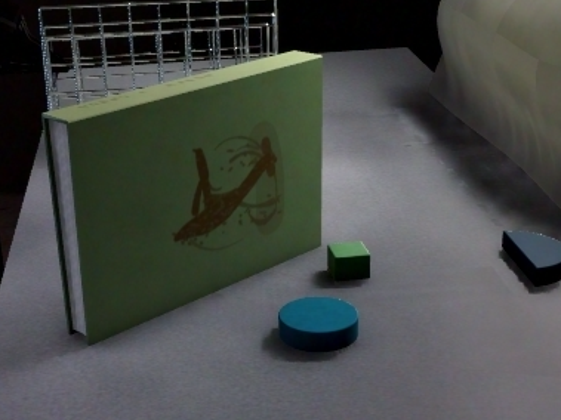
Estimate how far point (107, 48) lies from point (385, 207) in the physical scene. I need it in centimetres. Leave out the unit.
216.3
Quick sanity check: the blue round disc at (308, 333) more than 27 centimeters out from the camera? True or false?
True.
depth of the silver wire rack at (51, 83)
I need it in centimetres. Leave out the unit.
105.9
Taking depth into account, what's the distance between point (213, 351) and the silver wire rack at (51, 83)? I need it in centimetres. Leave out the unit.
50.5
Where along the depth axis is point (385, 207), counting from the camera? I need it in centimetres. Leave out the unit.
89.4
